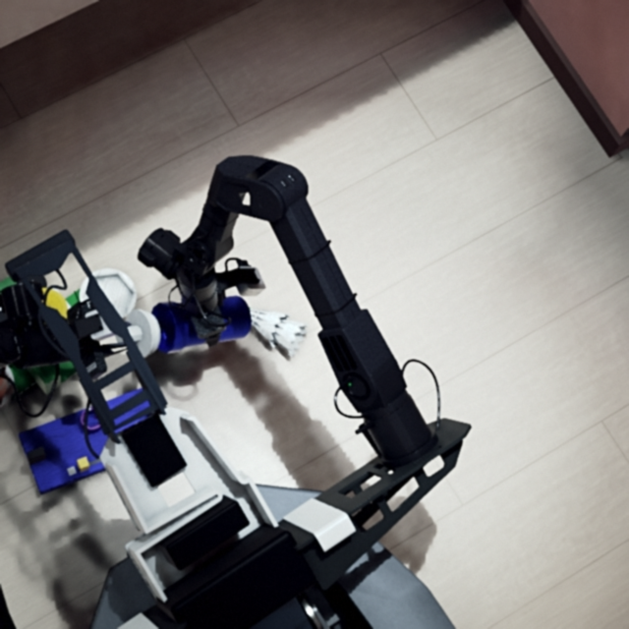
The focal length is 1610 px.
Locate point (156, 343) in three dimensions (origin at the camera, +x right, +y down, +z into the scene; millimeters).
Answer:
(-249, 46, 2543)

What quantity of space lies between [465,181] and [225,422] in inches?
24.83

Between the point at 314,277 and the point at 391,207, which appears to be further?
the point at 391,207

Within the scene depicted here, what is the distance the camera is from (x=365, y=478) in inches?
94.19

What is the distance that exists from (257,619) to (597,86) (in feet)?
4.030

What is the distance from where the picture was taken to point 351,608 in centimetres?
245.8

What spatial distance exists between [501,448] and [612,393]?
0.754 feet

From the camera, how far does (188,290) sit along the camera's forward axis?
8.013 feet

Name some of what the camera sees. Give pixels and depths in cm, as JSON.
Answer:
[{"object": "shuttlecock", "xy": [282, 337], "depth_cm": 274.9}]

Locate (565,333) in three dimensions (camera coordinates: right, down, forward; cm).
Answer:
(44.7, 3.4, 286.9)

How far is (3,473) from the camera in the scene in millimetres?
2668

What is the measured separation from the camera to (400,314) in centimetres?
283.9

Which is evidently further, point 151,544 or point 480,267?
point 480,267

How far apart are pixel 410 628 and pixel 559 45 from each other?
1.153 m

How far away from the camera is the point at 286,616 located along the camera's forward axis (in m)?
2.258

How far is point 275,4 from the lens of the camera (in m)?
2.984

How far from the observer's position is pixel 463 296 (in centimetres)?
286.4

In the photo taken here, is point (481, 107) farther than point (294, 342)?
Yes
